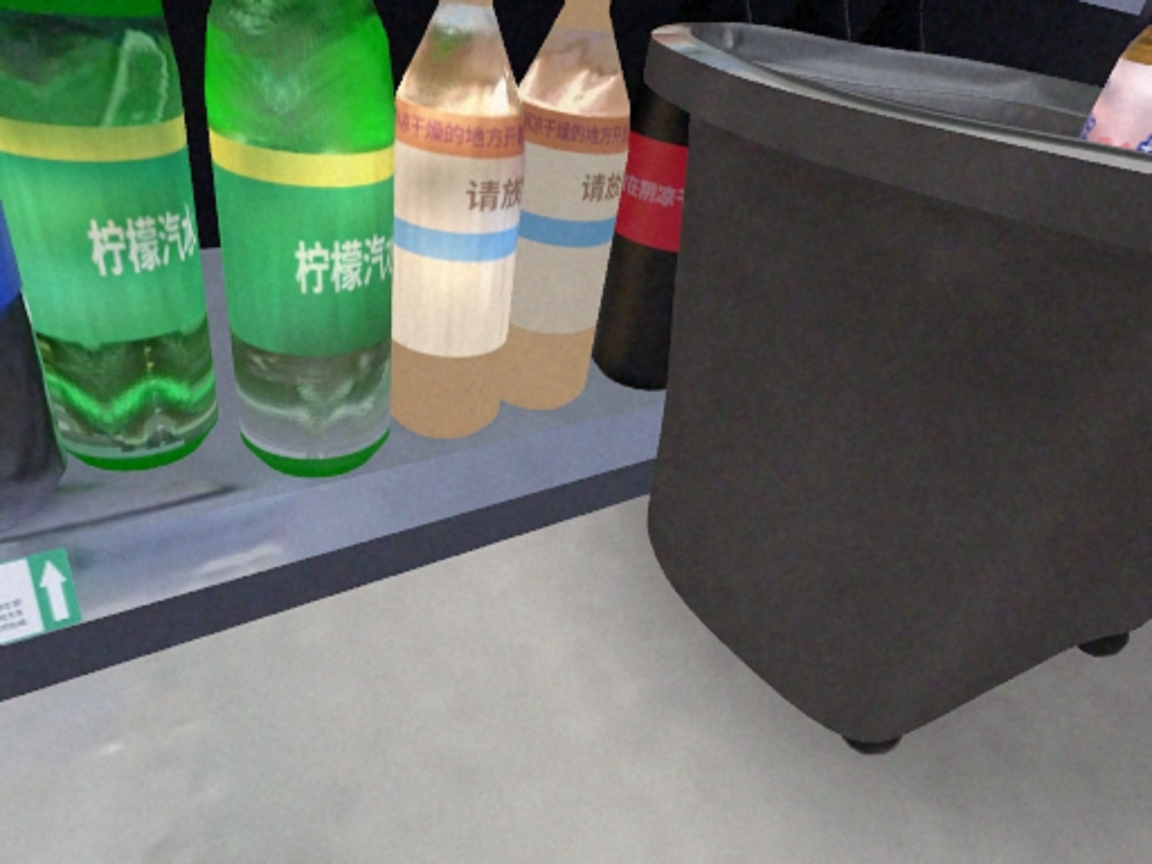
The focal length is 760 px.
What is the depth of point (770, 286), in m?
0.396
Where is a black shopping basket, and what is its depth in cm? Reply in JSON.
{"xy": [874, 329], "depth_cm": 35.2}
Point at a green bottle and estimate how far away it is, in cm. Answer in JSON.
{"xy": [300, 138], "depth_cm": 36.7}
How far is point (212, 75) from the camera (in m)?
0.365
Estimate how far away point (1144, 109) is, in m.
0.417
